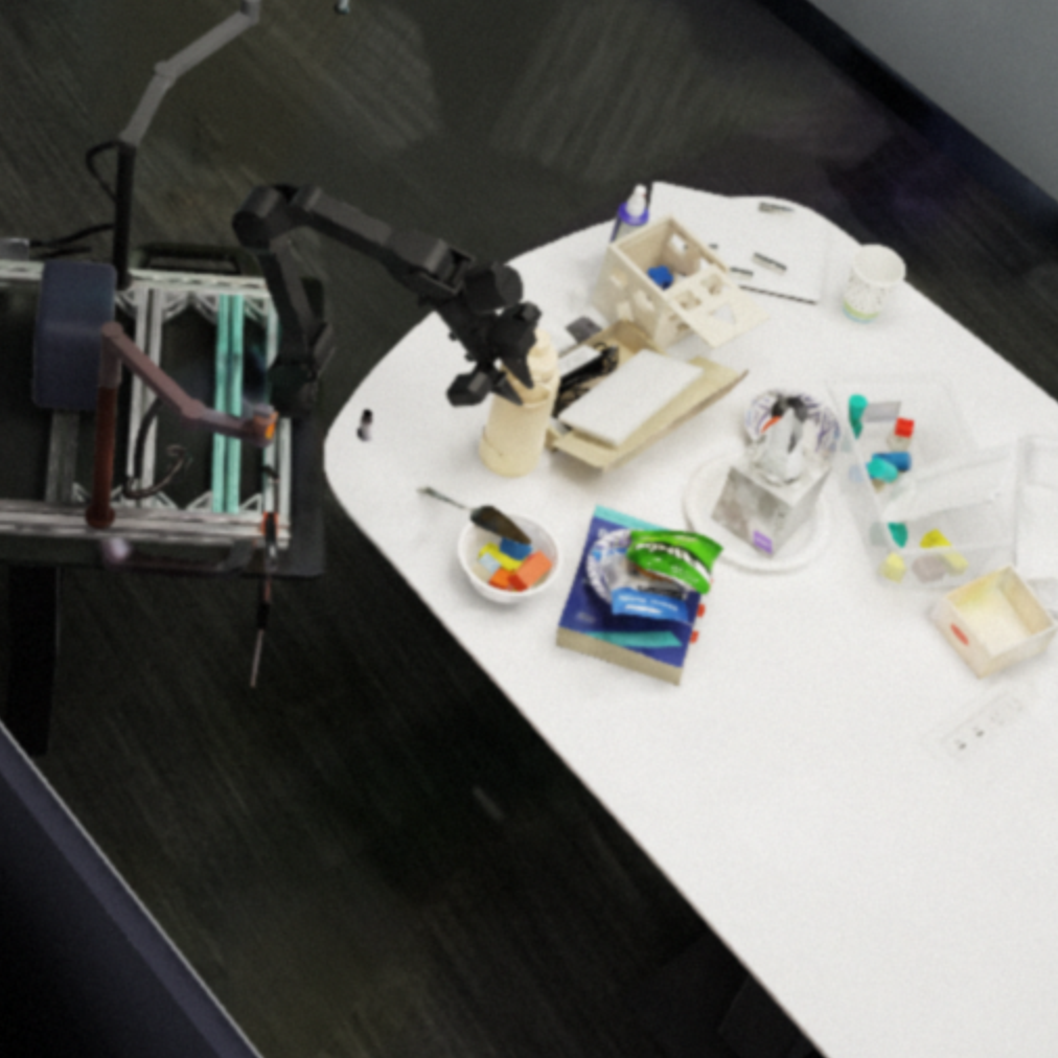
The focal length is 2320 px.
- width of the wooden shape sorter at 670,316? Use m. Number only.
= 0.17
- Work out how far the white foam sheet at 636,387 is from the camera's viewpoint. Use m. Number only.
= 3.58
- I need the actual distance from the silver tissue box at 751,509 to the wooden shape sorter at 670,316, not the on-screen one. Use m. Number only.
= 0.39
